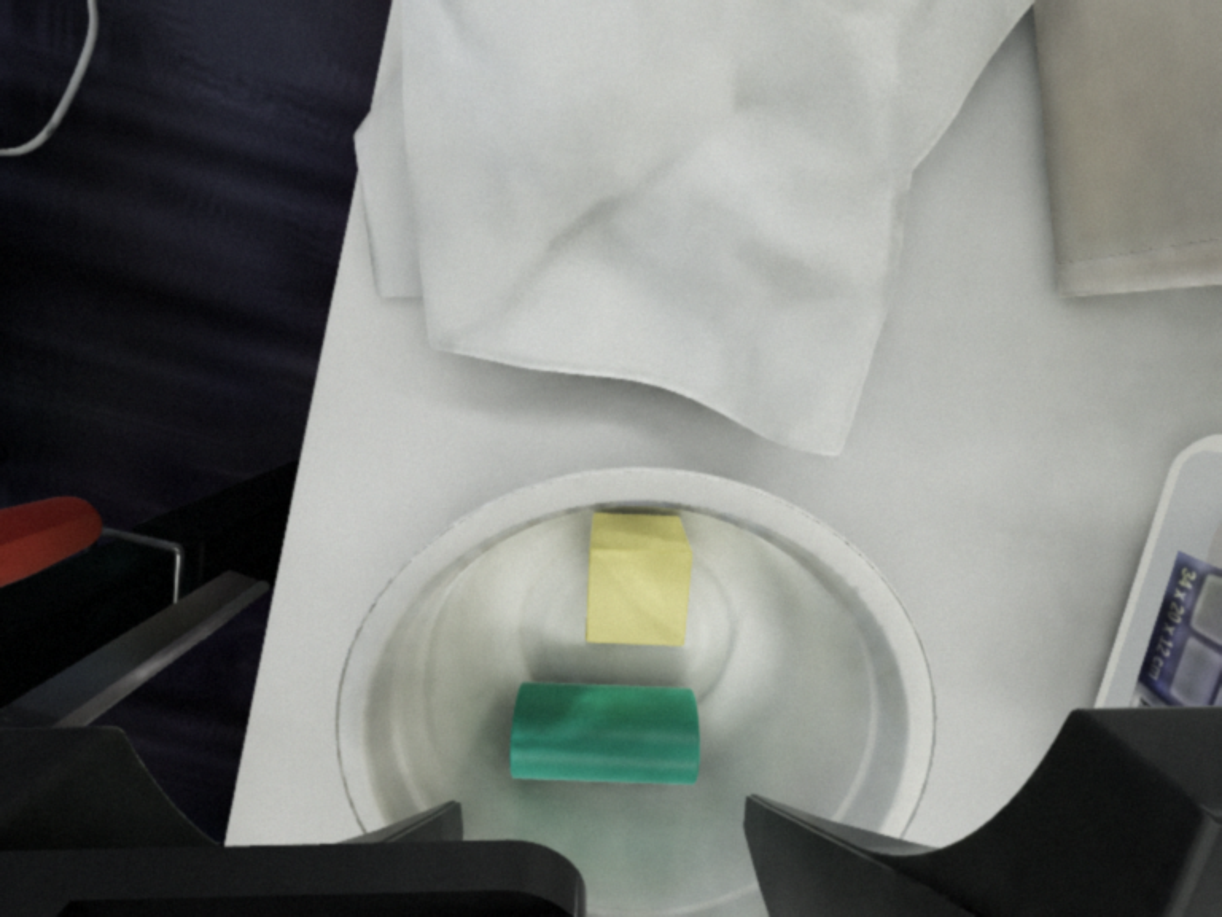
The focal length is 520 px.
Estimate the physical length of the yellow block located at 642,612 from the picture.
0.041 m.

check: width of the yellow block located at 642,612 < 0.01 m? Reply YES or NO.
NO.

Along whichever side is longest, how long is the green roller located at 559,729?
0.060 m.

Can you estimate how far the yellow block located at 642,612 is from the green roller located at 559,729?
0.051 m.

